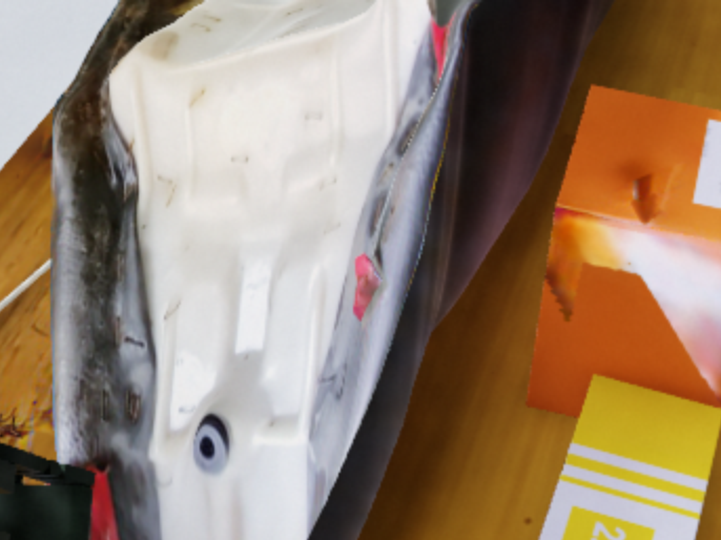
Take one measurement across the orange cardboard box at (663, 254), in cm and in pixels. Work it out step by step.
True size ≈ 12.7 cm
Endpoints: (637, 386), (693, 105)
Apparent size = sqrt((693 - 637)^2 + (386 - 105)^2) = 287 px
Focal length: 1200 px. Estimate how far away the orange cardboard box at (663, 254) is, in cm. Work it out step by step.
Distance = focal length * true size / apparent size = 1200 * 12.7 / 287 = 53.1 cm
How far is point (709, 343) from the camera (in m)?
0.52
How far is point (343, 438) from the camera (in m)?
0.41
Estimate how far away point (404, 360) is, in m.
0.42
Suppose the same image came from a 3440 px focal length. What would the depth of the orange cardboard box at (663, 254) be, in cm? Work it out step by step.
Distance = focal length * true size / apparent size = 3440 * 12.7 / 287 = 152.2 cm
